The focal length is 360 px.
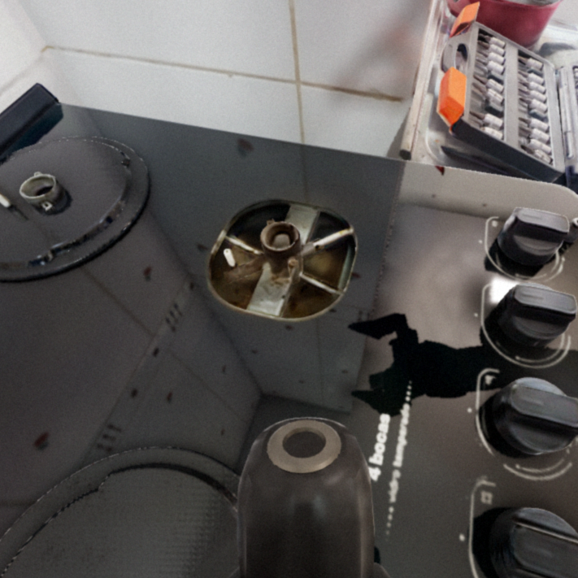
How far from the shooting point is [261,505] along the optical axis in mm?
58

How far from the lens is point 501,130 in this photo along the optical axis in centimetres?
33.9

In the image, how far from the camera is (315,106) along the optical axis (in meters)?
0.443

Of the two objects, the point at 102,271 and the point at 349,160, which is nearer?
the point at 102,271

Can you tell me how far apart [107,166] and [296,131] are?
0.243m

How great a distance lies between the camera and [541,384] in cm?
19.3

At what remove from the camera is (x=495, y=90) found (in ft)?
1.226

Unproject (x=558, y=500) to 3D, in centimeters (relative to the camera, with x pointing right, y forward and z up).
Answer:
(14.7, 18.1, -11.6)

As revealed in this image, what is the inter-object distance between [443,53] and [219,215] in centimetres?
30.3

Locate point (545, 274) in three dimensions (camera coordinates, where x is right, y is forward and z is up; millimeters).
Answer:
(194, 250, 11)

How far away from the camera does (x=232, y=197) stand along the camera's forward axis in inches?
12.69

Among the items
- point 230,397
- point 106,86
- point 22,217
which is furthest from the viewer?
point 106,86

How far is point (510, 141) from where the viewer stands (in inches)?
12.91

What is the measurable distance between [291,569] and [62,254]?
308 millimetres

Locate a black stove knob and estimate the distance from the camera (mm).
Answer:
(531, 560), 146 mm

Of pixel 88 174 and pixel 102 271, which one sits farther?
pixel 88 174

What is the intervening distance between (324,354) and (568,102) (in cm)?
43.0

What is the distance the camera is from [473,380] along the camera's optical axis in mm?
219
